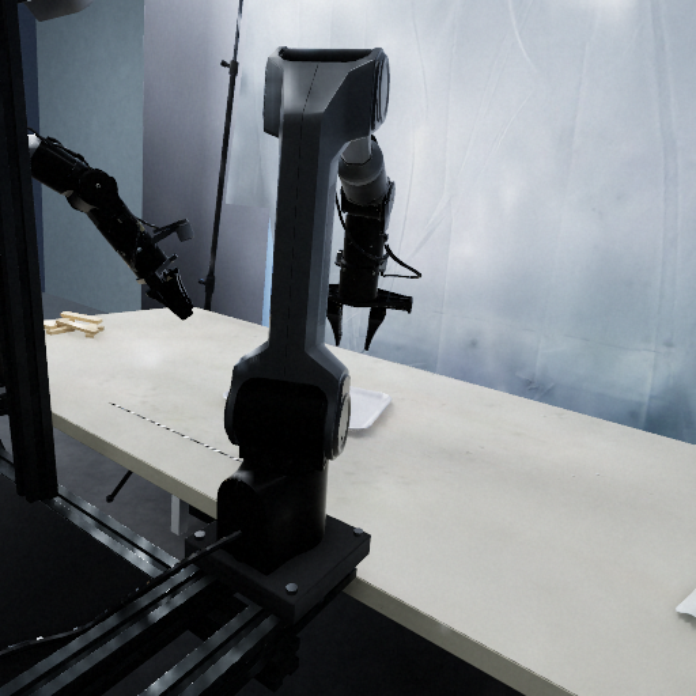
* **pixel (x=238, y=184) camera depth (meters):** 1.66
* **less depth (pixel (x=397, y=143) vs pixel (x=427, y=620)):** pixel (x=427, y=620)
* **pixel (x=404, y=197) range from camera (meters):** 1.32
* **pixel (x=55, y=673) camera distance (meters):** 0.35
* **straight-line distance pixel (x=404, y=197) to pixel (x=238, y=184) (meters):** 0.61
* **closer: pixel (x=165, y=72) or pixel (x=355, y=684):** pixel (x=355, y=684)
